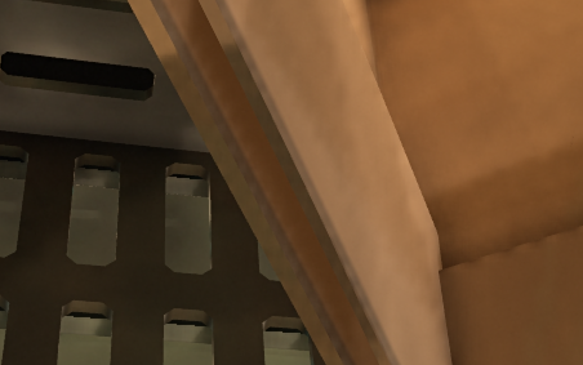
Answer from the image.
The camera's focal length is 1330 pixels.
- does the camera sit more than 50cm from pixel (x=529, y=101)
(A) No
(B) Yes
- A
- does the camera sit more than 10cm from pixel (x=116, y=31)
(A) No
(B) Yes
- B
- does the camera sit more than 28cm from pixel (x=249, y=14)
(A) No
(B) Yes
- A
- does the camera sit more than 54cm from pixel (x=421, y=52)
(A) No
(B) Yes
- A
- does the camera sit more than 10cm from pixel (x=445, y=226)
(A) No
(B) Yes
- B
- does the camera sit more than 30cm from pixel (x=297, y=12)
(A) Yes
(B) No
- B
